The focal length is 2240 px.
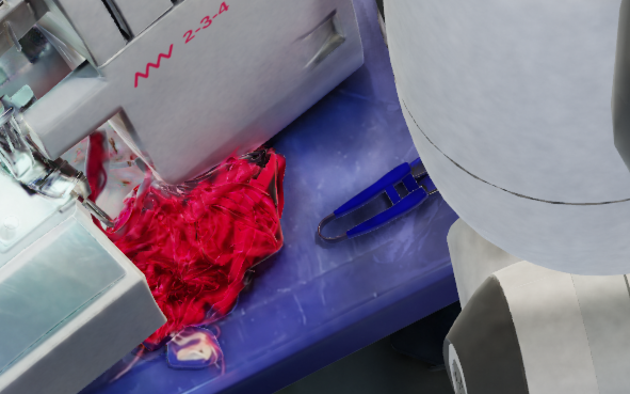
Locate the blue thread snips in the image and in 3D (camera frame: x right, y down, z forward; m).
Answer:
[418,169], at (0.054, -0.015, 1.175)

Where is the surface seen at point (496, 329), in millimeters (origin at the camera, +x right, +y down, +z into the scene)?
(67, 49, 829)

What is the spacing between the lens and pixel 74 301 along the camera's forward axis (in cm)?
105.2

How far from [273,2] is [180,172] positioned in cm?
10.7

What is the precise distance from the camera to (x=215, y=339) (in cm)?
115.9

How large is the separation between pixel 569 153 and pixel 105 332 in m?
0.525

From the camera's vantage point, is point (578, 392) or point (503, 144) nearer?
point (503, 144)

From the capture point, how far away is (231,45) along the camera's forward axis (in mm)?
1093

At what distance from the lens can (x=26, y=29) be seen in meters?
1.034

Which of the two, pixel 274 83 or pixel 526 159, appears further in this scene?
pixel 274 83

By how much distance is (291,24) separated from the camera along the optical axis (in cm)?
111.1

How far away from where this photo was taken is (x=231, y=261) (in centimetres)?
114.8

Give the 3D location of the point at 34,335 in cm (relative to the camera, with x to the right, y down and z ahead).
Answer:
(-13.1, 6.5, 104.8)

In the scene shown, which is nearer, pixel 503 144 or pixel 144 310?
pixel 503 144

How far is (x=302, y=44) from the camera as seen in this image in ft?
3.703

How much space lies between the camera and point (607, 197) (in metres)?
0.602

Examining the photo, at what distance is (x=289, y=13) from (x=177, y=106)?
0.072 metres

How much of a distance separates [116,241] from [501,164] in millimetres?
575
